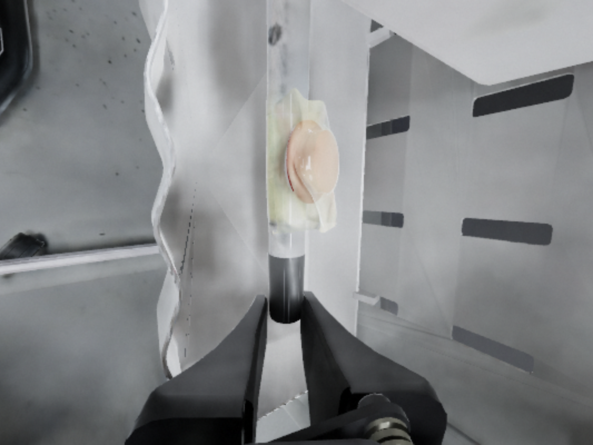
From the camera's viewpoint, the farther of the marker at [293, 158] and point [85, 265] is point [85, 265].
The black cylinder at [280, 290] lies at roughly 10 cm from the camera.
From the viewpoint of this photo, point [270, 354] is 13 cm away.
